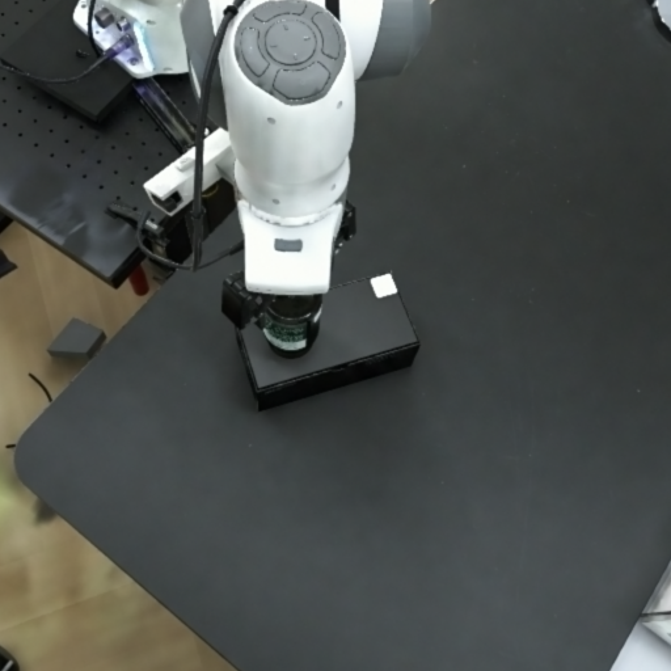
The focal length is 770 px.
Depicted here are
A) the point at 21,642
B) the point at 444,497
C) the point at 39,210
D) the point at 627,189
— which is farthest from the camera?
the point at 21,642

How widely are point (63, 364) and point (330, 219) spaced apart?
129.5cm

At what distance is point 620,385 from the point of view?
978 mm

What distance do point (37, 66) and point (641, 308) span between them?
890 millimetres

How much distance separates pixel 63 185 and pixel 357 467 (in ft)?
1.80

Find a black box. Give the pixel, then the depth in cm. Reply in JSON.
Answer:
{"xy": [279, 392], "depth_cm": 89.3}

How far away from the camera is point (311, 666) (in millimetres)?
831

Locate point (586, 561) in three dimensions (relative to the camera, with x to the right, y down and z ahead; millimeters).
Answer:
(284, 256, 892)

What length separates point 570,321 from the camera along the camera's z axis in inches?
39.70

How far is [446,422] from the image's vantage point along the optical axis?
0.95 meters

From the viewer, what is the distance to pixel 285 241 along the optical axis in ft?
1.88

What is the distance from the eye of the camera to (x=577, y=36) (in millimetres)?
1199

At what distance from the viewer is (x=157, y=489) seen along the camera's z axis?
893 mm

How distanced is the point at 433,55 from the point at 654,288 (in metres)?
0.47

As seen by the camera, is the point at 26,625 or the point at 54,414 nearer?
the point at 54,414

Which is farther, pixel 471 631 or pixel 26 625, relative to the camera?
pixel 26 625

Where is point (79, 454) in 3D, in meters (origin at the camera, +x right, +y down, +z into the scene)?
(-0.304, 0.141, 0.903)

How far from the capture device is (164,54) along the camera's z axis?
40.98 inches
